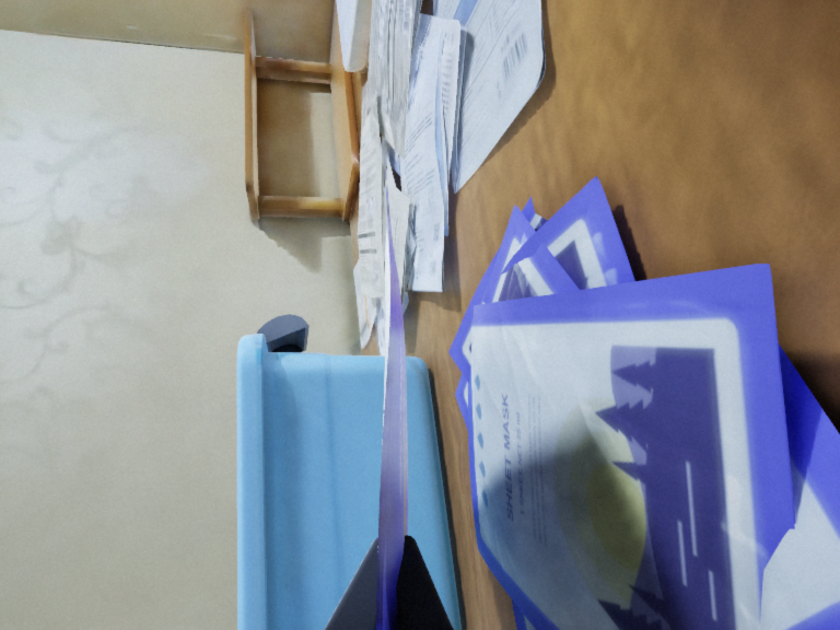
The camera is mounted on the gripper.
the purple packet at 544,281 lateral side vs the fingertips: right
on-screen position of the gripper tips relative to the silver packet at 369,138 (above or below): below
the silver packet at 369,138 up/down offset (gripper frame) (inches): up by 4
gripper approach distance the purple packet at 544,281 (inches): 3
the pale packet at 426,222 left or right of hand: right
